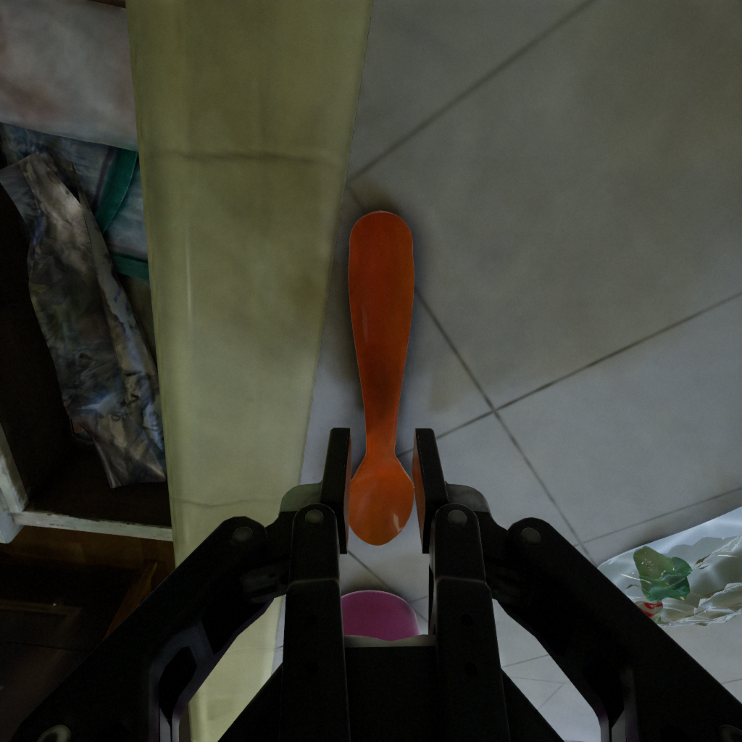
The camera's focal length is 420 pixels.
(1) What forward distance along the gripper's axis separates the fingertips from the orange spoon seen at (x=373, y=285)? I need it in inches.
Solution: 0.5 in or so.
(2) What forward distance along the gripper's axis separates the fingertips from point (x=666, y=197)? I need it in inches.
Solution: 0.8 in or so.
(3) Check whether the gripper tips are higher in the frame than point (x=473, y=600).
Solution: Yes.
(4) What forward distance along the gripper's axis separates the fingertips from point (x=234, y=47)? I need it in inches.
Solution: 0.5 in or so.
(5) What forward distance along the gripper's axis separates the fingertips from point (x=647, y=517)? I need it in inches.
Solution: 1.0 in or so.
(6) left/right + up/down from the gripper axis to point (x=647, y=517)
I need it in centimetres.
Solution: The gripper should go 13.6 cm right and 6.7 cm down.
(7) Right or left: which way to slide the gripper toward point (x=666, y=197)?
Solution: It's right for point (x=666, y=197).
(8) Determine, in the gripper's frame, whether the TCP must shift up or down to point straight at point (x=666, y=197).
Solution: To aim directly at point (x=666, y=197), the end effector must shift, in its own frame, up.
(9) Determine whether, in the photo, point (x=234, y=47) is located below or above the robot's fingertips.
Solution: In the photo, point (x=234, y=47) is above the robot's fingertips.
